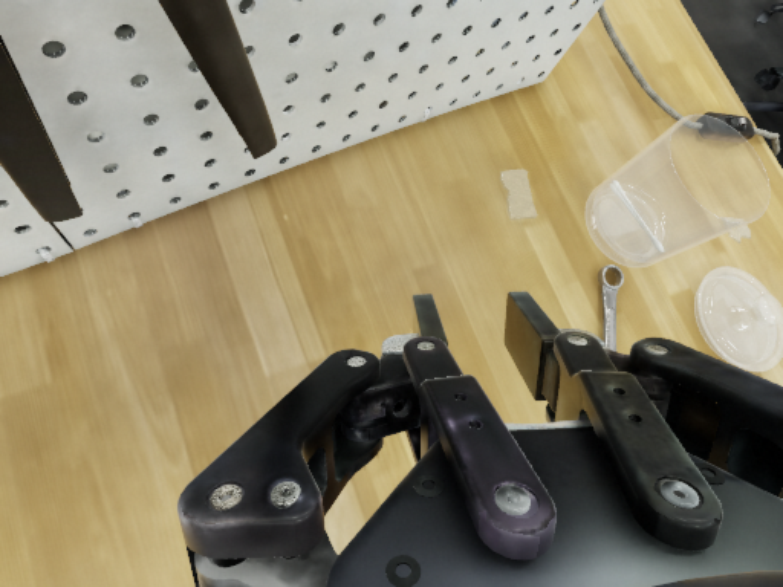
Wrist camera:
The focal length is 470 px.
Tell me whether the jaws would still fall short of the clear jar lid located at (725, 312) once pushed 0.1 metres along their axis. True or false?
true

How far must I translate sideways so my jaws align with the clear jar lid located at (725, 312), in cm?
26.1 centimetres right

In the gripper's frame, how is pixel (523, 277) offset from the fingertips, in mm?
83 millimetres right, 56 millimetres down and 189 millimetres forward

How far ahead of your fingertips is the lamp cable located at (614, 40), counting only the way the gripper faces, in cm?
roughly 34.9 centimetres

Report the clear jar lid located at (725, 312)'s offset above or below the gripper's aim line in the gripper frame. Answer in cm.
9.3 centimetres down

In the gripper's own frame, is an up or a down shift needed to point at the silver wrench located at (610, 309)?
down

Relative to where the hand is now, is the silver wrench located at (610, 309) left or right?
right

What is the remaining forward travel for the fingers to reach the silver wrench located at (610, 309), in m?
roughly 0.183 metres

